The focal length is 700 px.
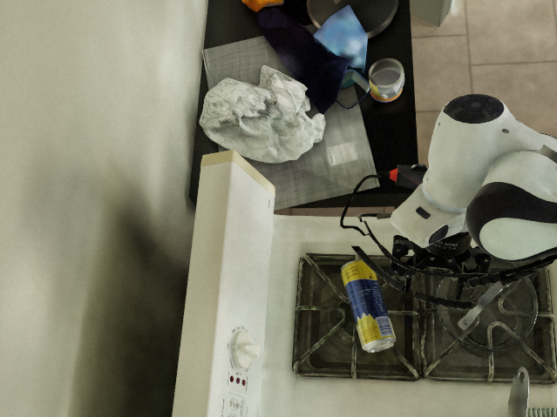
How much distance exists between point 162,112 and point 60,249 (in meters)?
0.514

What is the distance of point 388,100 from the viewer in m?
1.567

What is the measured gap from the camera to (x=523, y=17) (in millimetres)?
2467

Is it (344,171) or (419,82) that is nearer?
(344,171)

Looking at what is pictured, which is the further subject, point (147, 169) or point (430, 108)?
point (430, 108)

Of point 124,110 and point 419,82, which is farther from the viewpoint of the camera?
point 419,82

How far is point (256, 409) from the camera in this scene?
1053mm

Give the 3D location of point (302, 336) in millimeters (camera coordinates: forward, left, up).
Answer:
(1230, -43, -224)

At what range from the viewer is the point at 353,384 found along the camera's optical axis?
1.187m

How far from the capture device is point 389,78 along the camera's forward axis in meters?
1.569

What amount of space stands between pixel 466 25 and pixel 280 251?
5.089 ft

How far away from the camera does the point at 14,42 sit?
0.869 metres

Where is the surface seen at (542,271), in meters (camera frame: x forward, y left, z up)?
(1.210, -0.458, -0.109)

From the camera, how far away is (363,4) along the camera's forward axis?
5.418ft

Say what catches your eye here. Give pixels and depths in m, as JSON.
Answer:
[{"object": "open cylindrical container", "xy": [390, 76], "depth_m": 1.572}, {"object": "grey frying pan", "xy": [518, 412], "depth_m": 1.023}, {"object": "grate", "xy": [510, 380], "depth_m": 1.145}, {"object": "crumpled white cloth", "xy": [265, 108], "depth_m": 1.535}]

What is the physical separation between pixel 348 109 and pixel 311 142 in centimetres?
11.5

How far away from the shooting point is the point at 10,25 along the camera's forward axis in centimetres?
85.9

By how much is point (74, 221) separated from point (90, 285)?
110 millimetres
